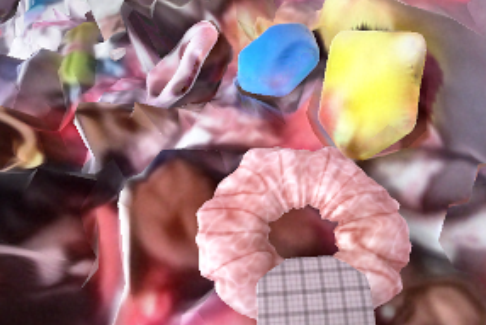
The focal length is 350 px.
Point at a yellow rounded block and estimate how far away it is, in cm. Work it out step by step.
Position in the image: (378, 118)
Opposite edges: (322, 86), (418, 100)
Apparent size = √((418 - 322)² + (100 - 86)²) = 97 px
Real size ≈ 4.9 cm
Distance = focal length × real size / apparent size = 350 × 4.9 / 97 = 17.7 cm
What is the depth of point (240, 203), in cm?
13.9
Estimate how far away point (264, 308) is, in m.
0.123
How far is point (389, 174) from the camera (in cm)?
16.3
